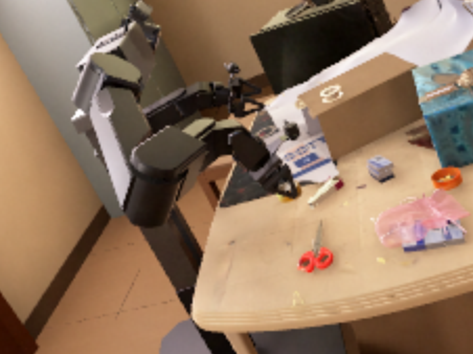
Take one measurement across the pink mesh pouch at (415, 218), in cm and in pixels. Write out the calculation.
Physical size ≈ 16.6 cm
Edge pixels: (375, 226), (466, 209)
Size in the image = √((466 − 375)² + (226 − 209)²) = 93 px
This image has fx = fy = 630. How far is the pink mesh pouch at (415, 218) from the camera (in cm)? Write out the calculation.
Distance = focal length × physical size ÷ size in the image = 630 × 16.6 ÷ 93 = 112.5 cm
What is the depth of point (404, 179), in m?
1.37
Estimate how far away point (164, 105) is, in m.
1.85
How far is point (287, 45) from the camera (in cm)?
246.3
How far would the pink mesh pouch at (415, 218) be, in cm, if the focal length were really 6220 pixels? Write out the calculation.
Distance = focal length × physical size ÷ size in the image = 6220 × 16.6 ÷ 93 = 1110.2 cm
